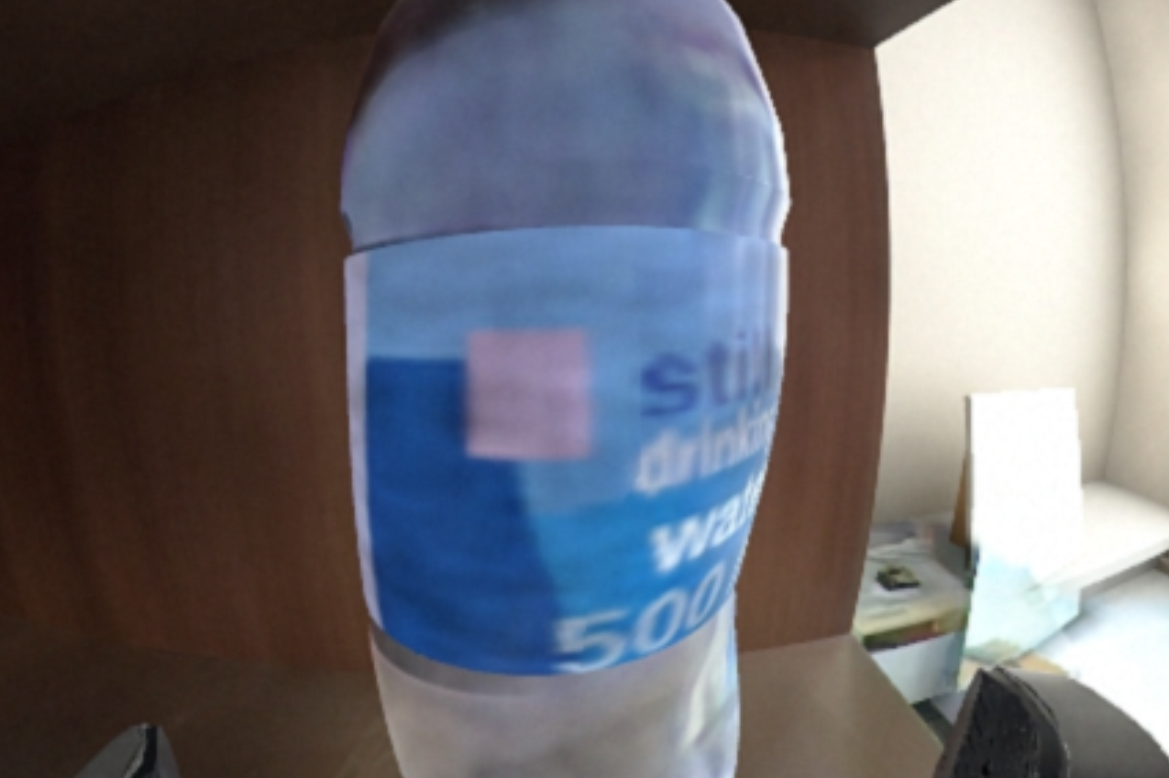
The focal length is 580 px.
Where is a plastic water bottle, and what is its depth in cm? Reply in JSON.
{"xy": [523, 64], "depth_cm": 4.4}
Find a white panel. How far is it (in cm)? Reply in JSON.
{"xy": [1021, 501], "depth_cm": 100.1}
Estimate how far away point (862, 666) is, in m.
0.206
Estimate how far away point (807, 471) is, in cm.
21.1
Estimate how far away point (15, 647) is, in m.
0.185
